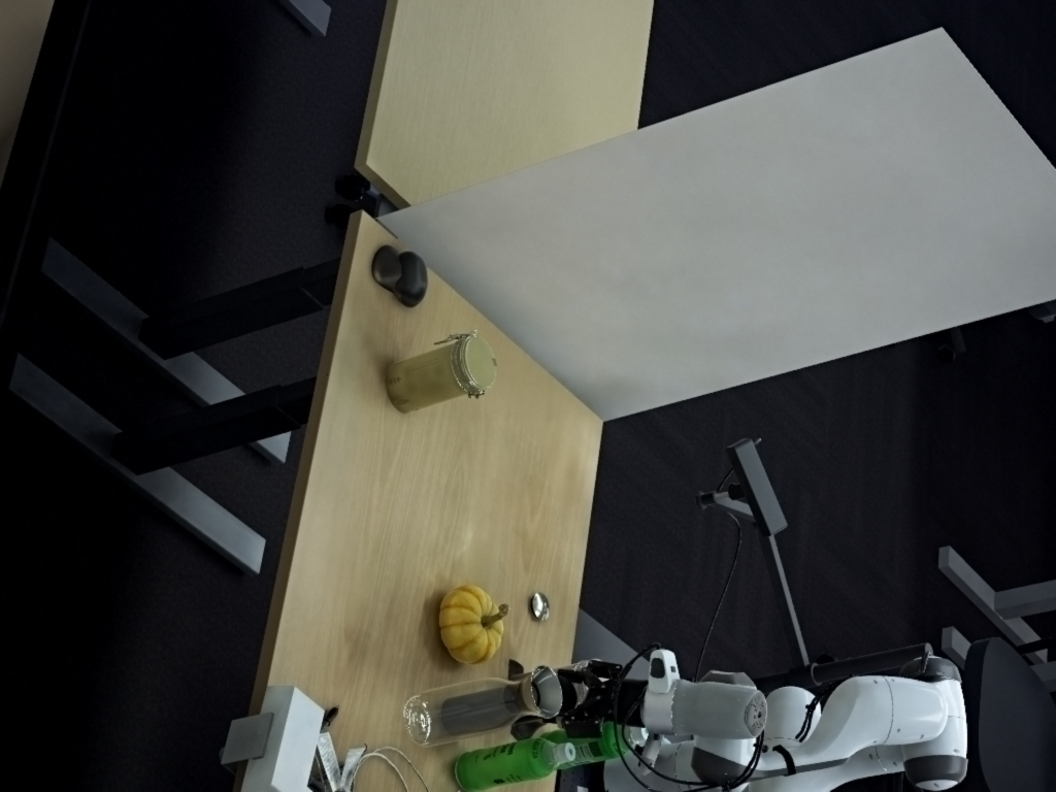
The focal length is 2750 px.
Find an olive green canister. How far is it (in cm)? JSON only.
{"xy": [423, 374], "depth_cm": 449.3}
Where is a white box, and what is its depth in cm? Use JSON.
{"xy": [268, 752], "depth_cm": 401.4}
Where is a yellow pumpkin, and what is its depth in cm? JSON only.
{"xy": [464, 615], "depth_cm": 446.5}
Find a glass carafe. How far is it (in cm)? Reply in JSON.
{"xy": [489, 698], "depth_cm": 427.0}
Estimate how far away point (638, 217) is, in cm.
459.5
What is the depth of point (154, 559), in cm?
521.3
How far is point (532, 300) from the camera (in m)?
4.836
